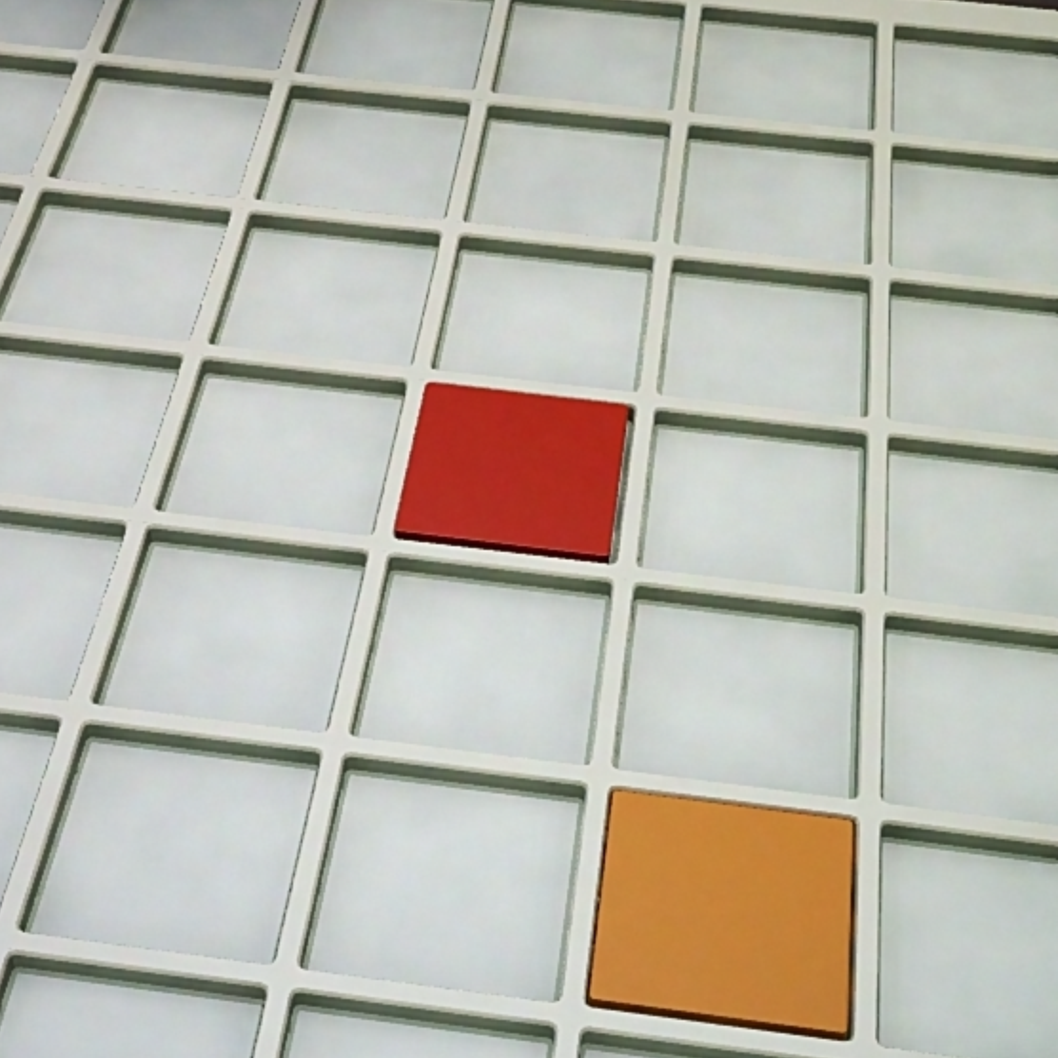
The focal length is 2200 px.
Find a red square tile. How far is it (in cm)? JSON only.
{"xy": [522, 503], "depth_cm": 26.4}
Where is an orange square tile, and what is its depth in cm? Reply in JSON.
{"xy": [712, 883], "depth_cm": 22.9}
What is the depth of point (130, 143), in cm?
31.4
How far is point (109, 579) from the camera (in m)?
0.26
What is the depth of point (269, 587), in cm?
25.9
